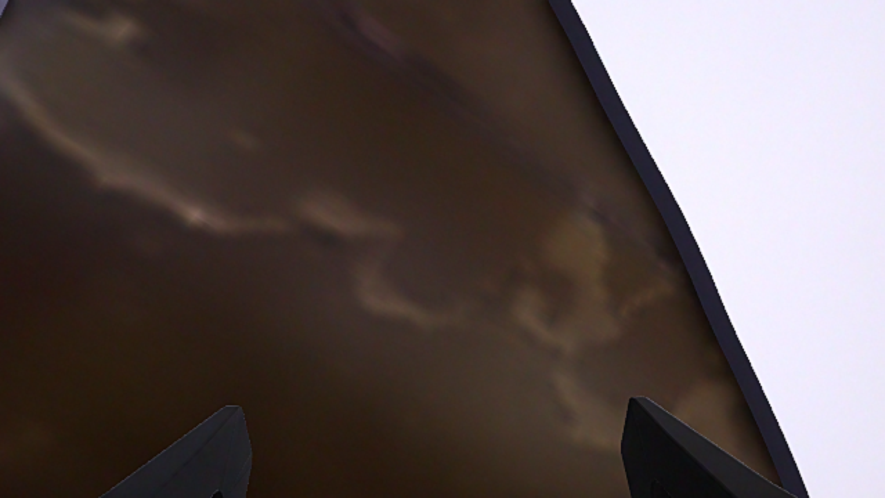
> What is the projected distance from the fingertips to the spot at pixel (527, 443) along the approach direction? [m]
The forward distance from the fingertips along the approach axis to the spot at pixel (527, 443) is 0.062 meters.
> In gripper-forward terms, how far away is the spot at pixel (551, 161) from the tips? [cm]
Only counting the approach direction, the spot at pixel (551, 161) is forward of the fingertip plane by 12.5 centimeters.
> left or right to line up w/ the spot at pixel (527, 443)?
The side of the gripper that the spot at pixel (527, 443) is on is the right.
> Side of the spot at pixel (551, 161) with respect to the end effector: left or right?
To line up with the spot at pixel (551, 161), the gripper must shift right.
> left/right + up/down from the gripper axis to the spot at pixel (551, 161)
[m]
Aligning the claw with the spot at pixel (551, 161) in the gripper's own frame takes 0.045 meters right and 0.010 meters up.
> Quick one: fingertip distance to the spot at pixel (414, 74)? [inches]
Measured at the fingertips, my distance to the spot at pixel (414, 74) is 5.3 inches.
